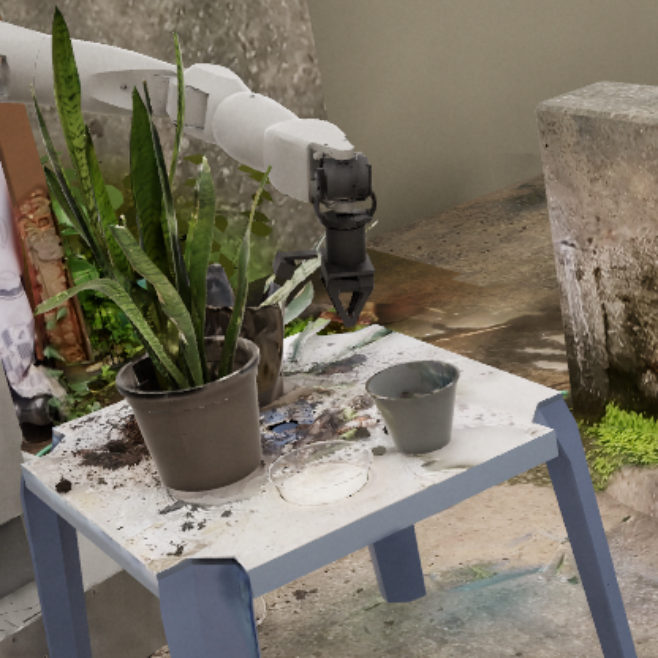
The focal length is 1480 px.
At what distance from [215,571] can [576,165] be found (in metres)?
1.528

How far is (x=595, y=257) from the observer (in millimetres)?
3124

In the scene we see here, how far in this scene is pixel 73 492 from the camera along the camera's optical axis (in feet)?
6.908

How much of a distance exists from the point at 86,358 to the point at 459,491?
2.208 m

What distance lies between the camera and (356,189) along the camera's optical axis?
2.032 meters

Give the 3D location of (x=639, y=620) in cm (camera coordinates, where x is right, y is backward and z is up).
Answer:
(54.5, -259.3, -51.2)

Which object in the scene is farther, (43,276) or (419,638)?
(43,276)

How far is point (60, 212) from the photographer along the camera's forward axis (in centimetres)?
393.0

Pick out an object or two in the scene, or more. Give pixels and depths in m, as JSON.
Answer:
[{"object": "clear plastic dish", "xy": [309, 478], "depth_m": 2.010}, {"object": "potted snake plant", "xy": [192, 393], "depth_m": 1.950}, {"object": "gray pot", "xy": [412, 416], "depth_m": 1.982}]

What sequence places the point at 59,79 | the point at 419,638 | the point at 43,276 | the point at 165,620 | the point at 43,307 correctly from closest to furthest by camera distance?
the point at 43,307 → the point at 165,620 → the point at 59,79 → the point at 419,638 → the point at 43,276

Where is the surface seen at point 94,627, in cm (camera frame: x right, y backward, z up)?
(-41.2, -257.4, -52.3)

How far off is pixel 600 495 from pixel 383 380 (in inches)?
43.82

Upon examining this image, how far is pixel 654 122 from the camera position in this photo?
9.319ft

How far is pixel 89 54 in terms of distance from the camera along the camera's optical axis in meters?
2.406

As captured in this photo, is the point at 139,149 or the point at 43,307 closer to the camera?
the point at 43,307

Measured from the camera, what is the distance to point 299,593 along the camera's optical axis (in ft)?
9.482

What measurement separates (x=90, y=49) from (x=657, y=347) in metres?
1.328

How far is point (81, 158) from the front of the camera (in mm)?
2004
